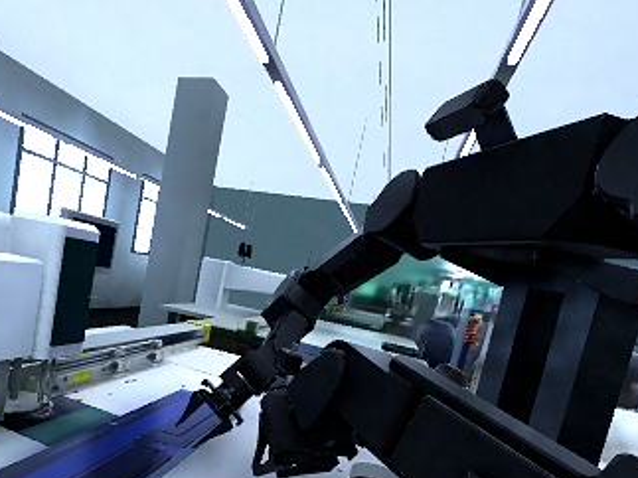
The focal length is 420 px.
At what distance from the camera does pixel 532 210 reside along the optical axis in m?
0.512

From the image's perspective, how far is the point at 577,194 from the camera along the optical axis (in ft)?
1.550

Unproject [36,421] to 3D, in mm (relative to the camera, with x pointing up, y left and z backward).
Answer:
(-340, 527, -629)

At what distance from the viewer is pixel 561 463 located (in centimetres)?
26.3

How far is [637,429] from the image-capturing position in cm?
139.0

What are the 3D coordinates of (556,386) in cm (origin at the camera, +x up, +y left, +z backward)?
(-19.4, -27.2, -57.0)

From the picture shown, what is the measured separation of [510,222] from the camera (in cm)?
53.3

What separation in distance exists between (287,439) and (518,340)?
39.4cm

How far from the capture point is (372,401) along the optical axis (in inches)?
13.50

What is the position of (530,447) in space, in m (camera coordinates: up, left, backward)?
(-0.133, -0.122, -0.274)

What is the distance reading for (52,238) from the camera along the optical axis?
2.129 feet

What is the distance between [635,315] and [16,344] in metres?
0.868

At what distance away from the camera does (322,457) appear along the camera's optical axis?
416mm

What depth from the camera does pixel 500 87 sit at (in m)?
0.543
